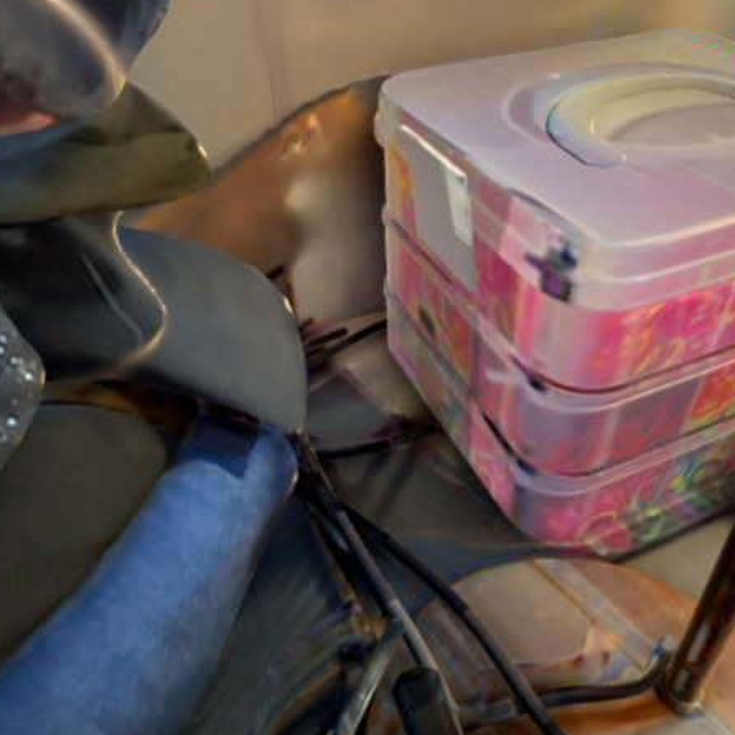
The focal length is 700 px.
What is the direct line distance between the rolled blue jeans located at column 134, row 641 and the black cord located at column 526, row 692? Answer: I get 0.114 metres.
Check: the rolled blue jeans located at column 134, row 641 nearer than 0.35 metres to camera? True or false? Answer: true
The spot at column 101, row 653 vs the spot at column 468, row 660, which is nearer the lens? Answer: The spot at column 101, row 653, it seems.
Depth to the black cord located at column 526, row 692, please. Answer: Maybe 0.209 metres.
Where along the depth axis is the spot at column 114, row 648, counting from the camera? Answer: Estimated at 0.159 metres.
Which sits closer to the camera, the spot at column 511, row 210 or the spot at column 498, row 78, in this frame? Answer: Closer: the spot at column 511, row 210
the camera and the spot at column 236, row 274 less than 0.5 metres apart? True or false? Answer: true
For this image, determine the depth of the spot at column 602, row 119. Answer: 0.241 metres or so.
